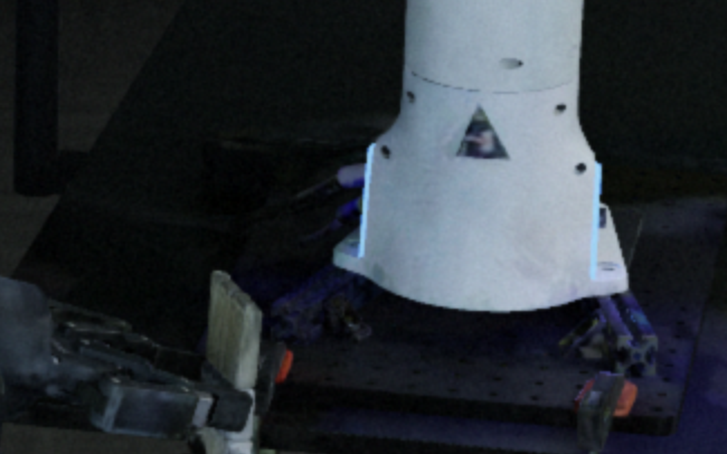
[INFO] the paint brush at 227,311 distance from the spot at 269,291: 0.54m
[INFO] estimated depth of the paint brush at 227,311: 3.05m
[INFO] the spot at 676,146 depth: 3.93m
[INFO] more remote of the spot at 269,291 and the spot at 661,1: the spot at 661,1
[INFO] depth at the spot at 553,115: 3.49m
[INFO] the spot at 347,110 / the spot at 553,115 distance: 0.50m
